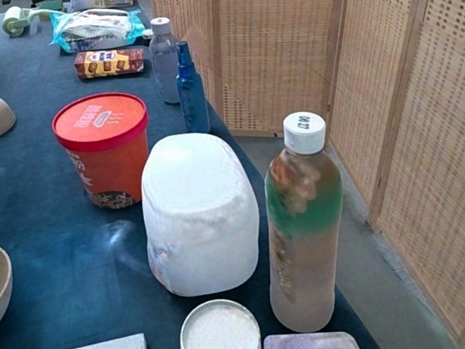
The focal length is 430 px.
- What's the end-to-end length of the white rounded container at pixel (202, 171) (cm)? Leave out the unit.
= 16.4
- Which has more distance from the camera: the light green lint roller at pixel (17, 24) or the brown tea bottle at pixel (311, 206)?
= light green lint roller
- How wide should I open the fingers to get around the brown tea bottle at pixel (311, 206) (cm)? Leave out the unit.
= 5.6
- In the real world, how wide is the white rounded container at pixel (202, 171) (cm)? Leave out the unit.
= 10.5
